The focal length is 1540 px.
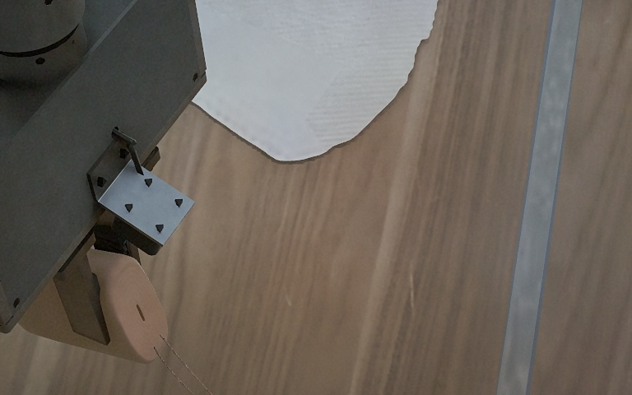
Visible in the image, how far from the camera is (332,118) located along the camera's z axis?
91.1 centimetres

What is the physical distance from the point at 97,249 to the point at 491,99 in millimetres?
293

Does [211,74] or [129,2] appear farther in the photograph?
[211,74]

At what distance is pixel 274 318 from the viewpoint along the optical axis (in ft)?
2.86

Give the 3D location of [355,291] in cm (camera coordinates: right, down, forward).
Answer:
(2.2, 5.4, 88.4)

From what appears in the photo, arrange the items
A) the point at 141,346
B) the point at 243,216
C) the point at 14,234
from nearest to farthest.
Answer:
the point at 14,234
the point at 141,346
the point at 243,216

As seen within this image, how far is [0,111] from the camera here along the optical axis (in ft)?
1.99

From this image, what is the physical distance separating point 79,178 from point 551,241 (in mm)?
354

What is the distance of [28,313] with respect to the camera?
774 mm

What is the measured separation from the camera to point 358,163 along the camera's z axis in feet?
2.98

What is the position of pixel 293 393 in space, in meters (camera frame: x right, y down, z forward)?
(-0.013, 0.110, 0.861)

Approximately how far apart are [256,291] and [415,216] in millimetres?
105

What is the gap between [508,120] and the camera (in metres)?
0.93

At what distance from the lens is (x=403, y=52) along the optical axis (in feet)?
3.05

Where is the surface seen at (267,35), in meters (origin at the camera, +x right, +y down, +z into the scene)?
(-0.029, -0.097, 0.922)

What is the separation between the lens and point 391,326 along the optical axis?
880 mm

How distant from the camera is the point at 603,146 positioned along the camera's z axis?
93.1 cm

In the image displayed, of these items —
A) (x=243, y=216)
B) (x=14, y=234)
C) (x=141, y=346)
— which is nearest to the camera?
(x=14, y=234)

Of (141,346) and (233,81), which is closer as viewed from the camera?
(141,346)

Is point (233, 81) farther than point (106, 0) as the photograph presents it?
Yes

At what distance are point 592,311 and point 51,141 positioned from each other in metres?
0.40

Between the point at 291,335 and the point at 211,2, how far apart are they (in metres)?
0.21

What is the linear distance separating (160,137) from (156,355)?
0.12 metres
